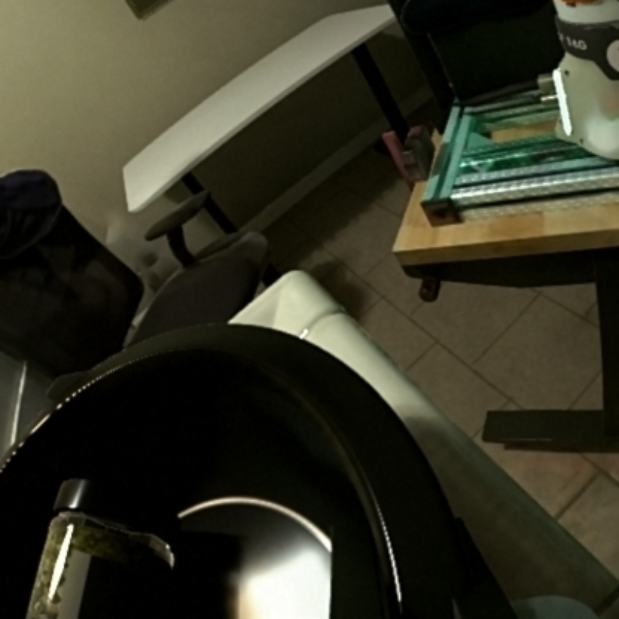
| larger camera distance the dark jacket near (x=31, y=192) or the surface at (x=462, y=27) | the dark jacket near (x=31, y=192) |
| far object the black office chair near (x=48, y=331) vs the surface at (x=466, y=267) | the black office chair near (x=48, y=331) |
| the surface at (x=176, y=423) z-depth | 6.0 inches |
